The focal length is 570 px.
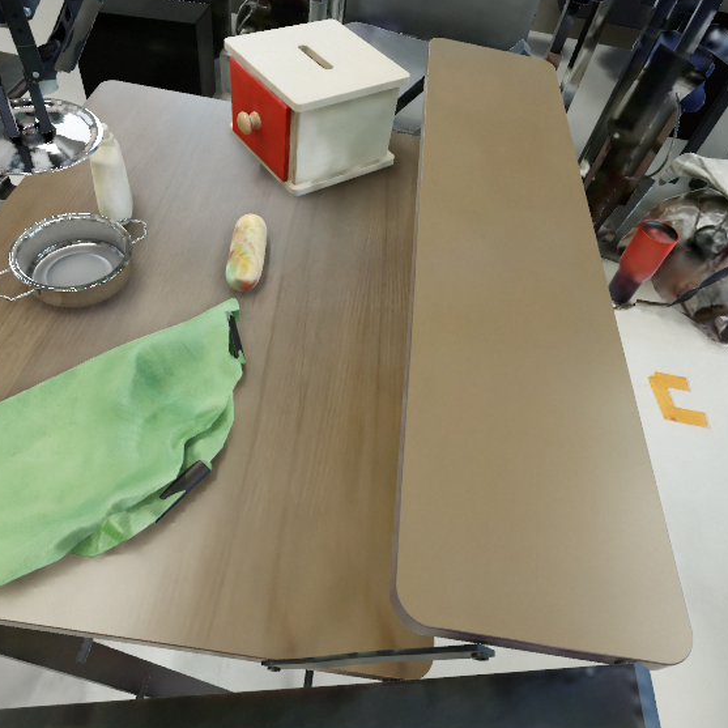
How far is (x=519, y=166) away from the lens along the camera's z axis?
20.08 inches

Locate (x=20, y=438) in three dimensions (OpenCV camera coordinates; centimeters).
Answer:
(-25.2, 5.4, 42.1)

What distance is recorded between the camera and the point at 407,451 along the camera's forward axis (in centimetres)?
31.8

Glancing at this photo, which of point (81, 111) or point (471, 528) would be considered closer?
point (471, 528)

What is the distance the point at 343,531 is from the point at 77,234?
37.6 centimetres

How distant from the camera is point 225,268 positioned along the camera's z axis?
55.6 cm

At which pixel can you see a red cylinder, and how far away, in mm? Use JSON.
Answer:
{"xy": [630, 268], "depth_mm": 1564}

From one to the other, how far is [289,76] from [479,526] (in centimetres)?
49.0

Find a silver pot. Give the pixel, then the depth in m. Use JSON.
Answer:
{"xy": [54, 252], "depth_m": 0.535}

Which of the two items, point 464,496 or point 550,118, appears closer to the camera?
point 464,496

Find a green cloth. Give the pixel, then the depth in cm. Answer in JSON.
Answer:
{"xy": [84, 475], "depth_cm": 40.7}

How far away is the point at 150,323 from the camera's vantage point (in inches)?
19.84

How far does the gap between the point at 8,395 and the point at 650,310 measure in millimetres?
1657

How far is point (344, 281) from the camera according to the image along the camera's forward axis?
1.868 ft

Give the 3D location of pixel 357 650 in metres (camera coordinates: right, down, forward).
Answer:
(-0.004, 0.183, 0.374)

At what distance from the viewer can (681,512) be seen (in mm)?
1281

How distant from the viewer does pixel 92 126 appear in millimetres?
428

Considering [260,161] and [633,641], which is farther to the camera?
[260,161]

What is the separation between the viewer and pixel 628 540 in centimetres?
30.8

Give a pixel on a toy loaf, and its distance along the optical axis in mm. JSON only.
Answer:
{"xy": [250, 251], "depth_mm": 542}

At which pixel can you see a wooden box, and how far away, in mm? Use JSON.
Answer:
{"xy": [303, 98], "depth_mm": 556}

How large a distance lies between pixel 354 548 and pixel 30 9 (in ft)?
1.342
